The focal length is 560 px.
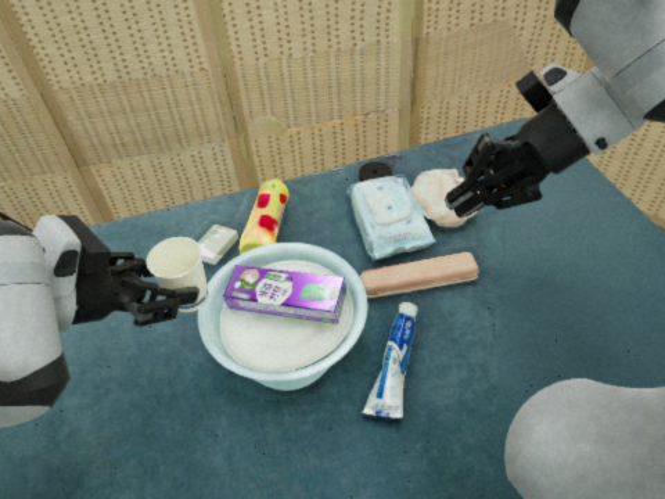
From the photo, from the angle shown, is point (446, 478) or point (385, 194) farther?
point (385, 194)

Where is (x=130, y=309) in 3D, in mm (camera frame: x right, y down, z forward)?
(-237, 71, 644)

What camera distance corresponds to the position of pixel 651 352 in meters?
0.856

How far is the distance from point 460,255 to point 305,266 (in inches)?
10.60

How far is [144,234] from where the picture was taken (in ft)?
3.548

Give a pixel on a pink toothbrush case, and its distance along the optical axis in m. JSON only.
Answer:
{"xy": [437, 275], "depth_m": 0.943}

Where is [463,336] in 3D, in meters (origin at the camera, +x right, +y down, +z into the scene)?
(0.204, 0.136, 0.890)

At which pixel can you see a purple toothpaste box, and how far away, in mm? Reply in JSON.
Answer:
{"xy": [302, 298], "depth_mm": 813}

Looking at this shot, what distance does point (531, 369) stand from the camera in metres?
0.845

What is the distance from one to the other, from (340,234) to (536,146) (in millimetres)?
455

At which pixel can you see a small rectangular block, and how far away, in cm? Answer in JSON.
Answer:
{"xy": [212, 239], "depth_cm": 103.4}

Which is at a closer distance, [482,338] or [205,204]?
[482,338]

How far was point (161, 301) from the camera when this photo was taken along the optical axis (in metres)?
0.661

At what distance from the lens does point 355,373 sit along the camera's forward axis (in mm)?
852

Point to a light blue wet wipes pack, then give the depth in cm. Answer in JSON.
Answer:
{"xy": [380, 229], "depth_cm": 99.2}

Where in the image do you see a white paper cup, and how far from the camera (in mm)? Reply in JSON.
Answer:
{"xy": [173, 270], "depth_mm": 771}

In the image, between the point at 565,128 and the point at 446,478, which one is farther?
the point at 446,478

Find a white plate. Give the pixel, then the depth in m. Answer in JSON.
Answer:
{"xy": [268, 334], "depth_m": 0.832}

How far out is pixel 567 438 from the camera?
1.194 ft

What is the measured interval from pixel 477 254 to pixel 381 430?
0.375 m

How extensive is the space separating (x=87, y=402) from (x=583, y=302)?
31.33 inches

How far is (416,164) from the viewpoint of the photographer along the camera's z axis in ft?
3.883

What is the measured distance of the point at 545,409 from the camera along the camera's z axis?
38.9 centimetres
